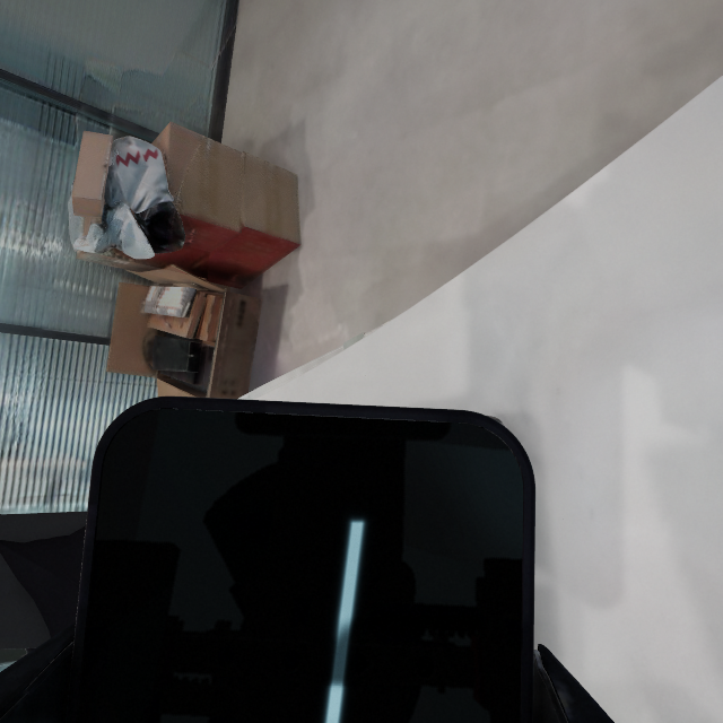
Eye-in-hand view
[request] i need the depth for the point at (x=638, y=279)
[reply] 21.5 cm
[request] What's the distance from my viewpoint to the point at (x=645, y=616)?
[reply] 20.0 cm
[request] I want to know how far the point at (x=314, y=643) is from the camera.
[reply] 8.5 cm
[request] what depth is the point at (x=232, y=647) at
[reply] 8.5 cm
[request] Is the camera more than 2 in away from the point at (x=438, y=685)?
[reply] yes
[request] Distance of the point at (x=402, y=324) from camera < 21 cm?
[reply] no
